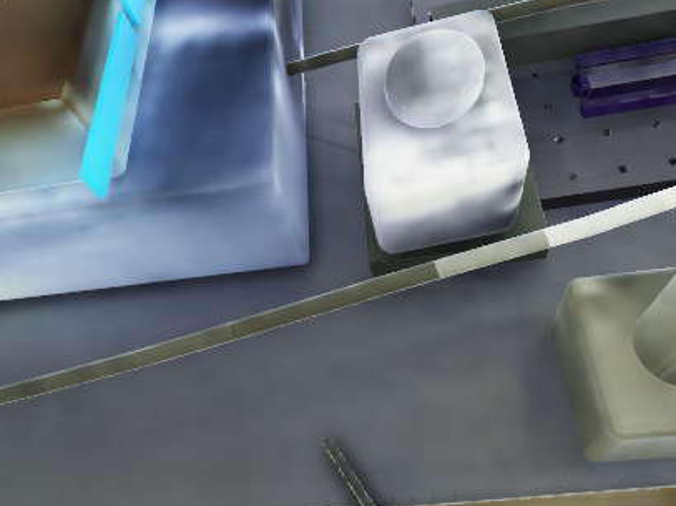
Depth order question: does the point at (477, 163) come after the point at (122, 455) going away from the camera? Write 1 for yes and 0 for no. 0
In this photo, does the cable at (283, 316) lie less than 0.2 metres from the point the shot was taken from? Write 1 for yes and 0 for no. 0
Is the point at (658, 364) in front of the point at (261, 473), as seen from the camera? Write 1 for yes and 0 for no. 1
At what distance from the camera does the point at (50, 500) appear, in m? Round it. 0.30 metres.
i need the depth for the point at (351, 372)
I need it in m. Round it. 0.30 metres.
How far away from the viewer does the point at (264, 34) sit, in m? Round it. 0.30 metres.
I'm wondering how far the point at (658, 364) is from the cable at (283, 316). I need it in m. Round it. 0.14 metres.
